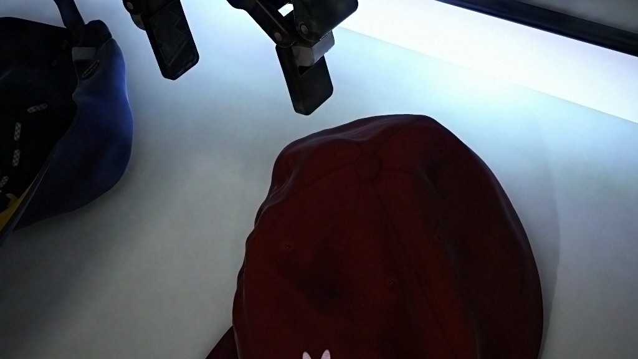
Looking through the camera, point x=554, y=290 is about 26.6 inches away.
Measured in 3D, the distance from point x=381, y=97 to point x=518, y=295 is 8.3 inches.
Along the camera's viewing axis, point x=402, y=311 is 23.7 inches out.
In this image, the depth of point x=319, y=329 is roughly 23.3 inches.
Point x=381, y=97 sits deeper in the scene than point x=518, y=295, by 6.2 inches.
